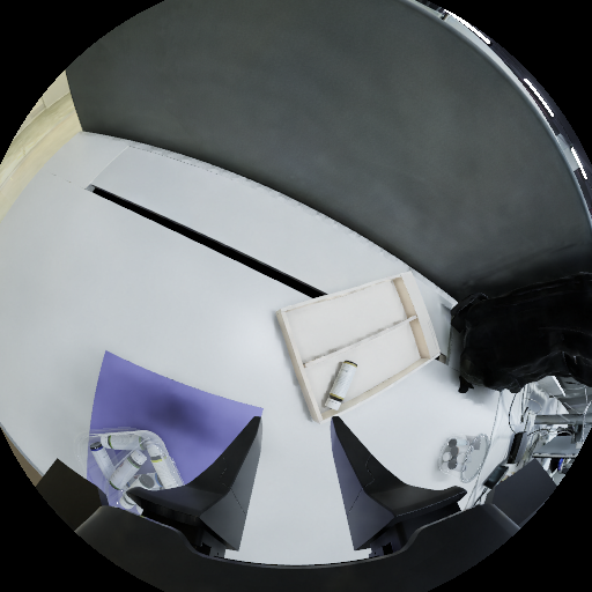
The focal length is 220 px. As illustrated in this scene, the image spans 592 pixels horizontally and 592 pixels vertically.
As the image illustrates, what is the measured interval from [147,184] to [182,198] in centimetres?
9.6

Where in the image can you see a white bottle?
(341, 384)

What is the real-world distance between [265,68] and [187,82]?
148mm

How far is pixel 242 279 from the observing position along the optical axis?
13.41 inches

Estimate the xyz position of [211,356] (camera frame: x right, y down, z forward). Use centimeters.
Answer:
(-12.1, 8.7, 29.4)

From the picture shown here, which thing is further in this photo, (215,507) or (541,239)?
(541,239)

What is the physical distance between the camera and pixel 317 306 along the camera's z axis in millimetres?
360

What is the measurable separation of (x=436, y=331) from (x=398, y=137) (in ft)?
1.302

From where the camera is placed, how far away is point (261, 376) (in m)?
0.306

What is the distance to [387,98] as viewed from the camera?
184 mm

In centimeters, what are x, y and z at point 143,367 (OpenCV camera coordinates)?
(-22.0, 10.3, 26.0)

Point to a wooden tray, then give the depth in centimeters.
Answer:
(384, 352), 37.2 centimeters

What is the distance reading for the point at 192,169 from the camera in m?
0.375

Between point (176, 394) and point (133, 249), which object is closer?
point (176, 394)

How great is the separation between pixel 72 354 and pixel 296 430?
0.385 meters

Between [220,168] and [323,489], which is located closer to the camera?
[323,489]

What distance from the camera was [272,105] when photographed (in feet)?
0.805

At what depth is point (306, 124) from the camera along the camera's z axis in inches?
10.30

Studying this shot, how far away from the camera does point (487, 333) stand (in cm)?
33.0
